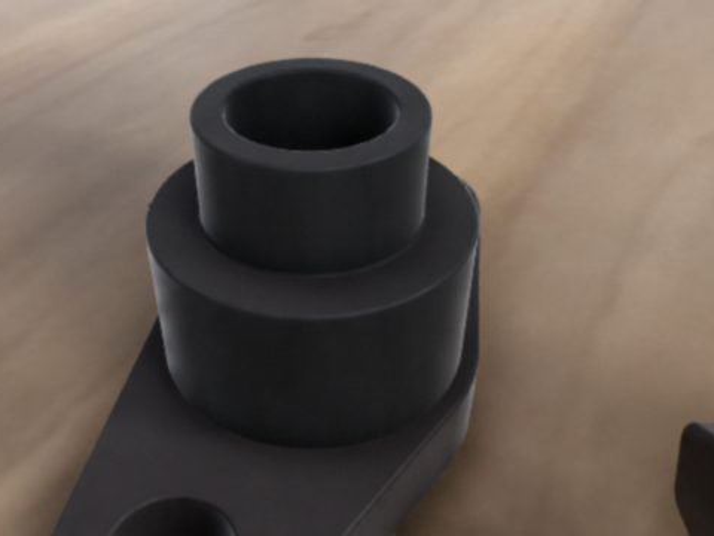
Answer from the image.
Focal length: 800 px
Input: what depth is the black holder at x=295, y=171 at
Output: 0.086 m.
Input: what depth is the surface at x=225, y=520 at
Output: 0.095 m.
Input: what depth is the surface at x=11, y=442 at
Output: 0.118 m.
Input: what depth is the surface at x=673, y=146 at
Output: 0.194 m.
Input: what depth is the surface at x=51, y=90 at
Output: 0.212 m.
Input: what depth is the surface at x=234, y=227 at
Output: 0.093 m.
